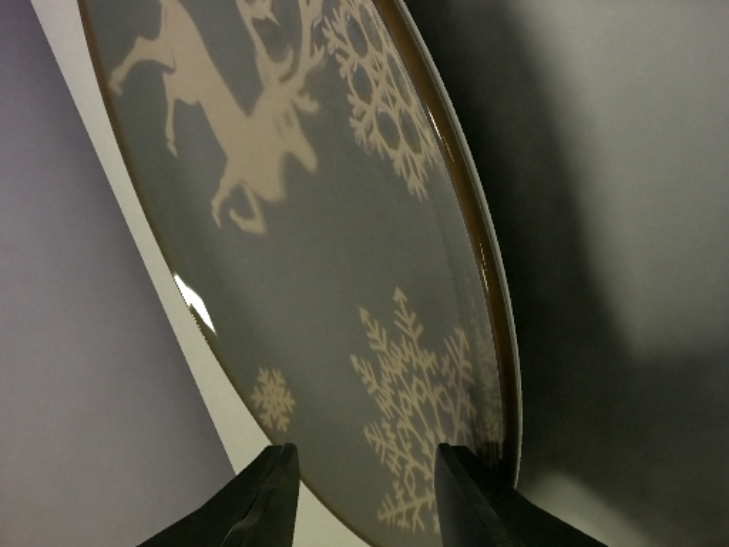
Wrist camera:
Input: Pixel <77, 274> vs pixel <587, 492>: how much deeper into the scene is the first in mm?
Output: 367 mm
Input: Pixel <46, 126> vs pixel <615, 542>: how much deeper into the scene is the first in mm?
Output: 350 mm
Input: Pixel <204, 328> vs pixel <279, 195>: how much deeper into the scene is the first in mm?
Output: 90 mm
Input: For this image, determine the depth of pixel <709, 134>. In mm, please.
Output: 81 mm
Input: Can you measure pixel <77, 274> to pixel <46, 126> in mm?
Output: 111 mm
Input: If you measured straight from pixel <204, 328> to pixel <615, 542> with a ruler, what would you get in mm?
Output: 192 mm
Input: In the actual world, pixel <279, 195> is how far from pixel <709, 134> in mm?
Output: 128 mm
